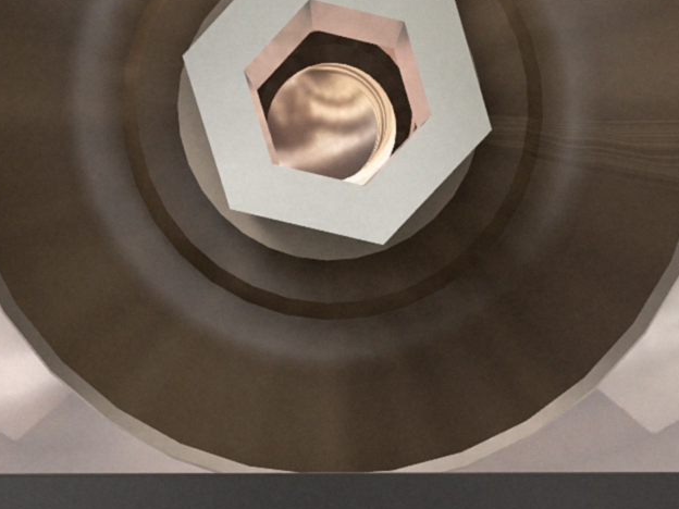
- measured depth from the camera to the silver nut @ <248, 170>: 61 millimetres
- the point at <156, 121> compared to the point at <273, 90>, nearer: the point at <156, 121>
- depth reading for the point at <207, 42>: 60 millimetres
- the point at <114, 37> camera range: 76 millimetres
